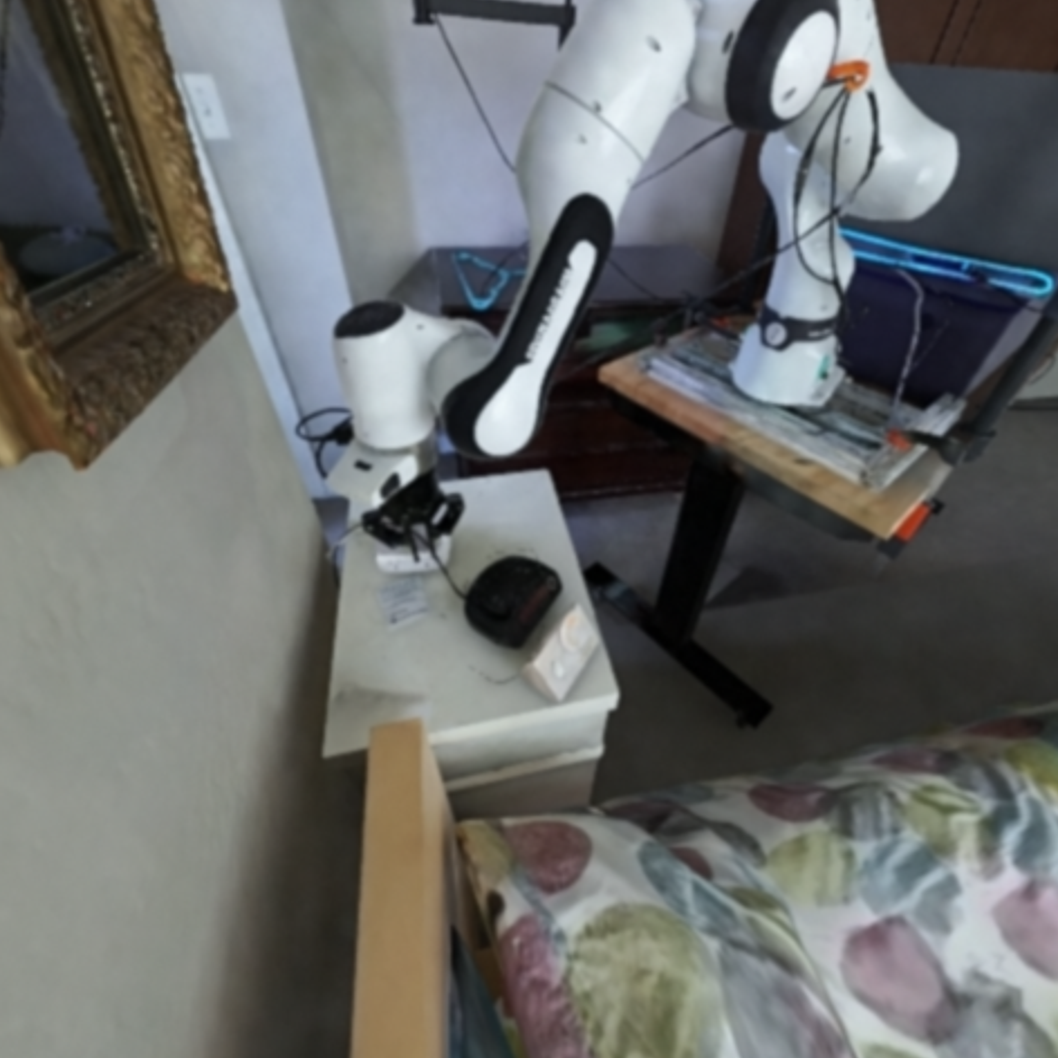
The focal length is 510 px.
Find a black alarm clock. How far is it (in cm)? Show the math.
Position in the image: (503, 604)
Endpoints: (481, 636), (536, 560)
Span in the image = √((536 - 481)² + (636 - 560)²) = 94 px
Real span ≈ 13.4 cm
Distance from the camera = focal length · real span / span in the image = 510 · 13.4 / 94 = 72.7 cm
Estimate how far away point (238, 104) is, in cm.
113.7
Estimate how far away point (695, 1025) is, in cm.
45.1
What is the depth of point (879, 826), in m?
0.770
